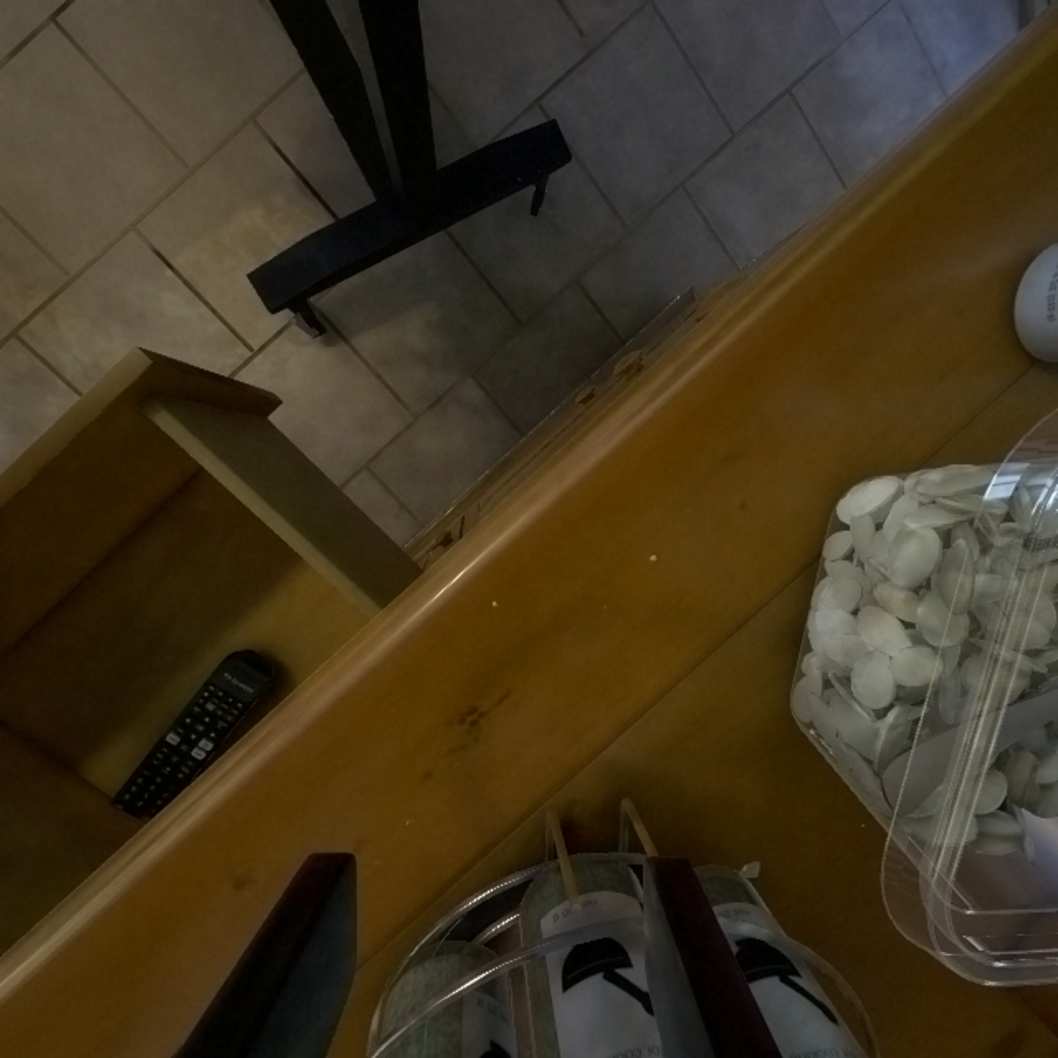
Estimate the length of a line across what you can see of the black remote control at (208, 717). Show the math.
True size ~ 17.4 cm
Edges: (130, 814), (260, 654)
Size in pixels = sqrt((260 - 130)**2 + (814 - 654)**2) = 206 px
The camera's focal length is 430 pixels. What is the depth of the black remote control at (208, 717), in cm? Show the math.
Depth = focal length * true size / size in pixels = 430 * 17.4 / 206 = 36.3 cm
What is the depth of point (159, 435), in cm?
27.6
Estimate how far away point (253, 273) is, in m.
0.763
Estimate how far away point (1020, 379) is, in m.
0.156
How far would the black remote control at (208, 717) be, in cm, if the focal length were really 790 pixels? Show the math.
Depth = focal length * true size / size in pixels = 790 * 17.4 / 206 = 66.7 cm
